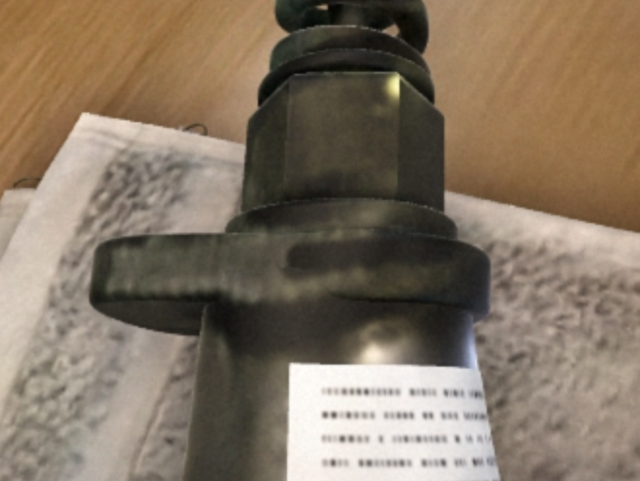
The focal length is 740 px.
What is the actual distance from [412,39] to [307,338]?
0.153ft

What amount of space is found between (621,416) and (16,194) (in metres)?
0.127

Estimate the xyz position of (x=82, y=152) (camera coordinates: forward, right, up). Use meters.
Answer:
(0.145, -0.046, 0.017)

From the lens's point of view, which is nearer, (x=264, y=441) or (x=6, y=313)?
(x=264, y=441)

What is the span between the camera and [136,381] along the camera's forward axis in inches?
5.13

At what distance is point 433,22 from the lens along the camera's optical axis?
6.64 inches

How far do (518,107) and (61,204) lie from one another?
97mm

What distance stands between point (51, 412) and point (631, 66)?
5.38 inches

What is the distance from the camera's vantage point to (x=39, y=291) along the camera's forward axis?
0.135 m

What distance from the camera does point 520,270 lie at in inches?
5.09

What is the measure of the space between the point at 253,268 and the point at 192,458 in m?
0.022

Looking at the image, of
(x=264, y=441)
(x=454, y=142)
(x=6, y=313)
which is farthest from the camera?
(x=454, y=142)

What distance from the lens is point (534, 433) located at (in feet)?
0.404

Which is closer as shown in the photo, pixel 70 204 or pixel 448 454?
pixel 448 454

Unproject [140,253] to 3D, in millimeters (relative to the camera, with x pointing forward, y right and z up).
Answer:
(92, -22, -2)

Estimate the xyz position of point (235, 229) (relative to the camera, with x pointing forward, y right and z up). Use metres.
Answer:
(0.090, -0.010, 0.001)

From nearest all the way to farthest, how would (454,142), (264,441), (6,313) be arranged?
(264,441)
(6,313)
(454,142)

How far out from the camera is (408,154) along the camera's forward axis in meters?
0.090

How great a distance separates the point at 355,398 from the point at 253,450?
0.040 ft

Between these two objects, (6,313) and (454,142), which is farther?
(454,142)

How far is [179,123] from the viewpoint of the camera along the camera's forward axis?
0.546 feet

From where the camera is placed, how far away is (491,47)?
0.543 feet

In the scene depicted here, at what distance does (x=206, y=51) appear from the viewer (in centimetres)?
17.1
